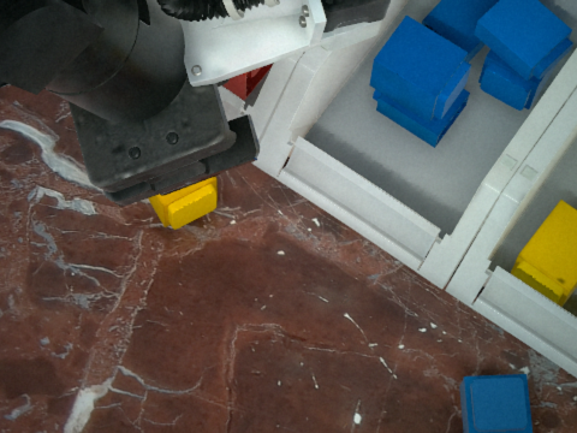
Quick one: depth of the spot at pixel [43, 428] (cm)? Digits only.
Answer:
92.2
Estimate the distance from the camera to the spot at pixel [131, 105]. (Unit: cm) Digits only.
Answer:
75.1
How far does the blue toy brick at [543, 41] lie from the point of view of this shot (cm)? Digits only.
Answer:
95.2
Checking: how far is the spot at pixel [29, 107] from my camera right now (cm)? Digits only.
Answer:
98.6
For this image, is the spot at pixel [474, 339] less than 150 centimeters away from the camera? True or false?
Answer:
true
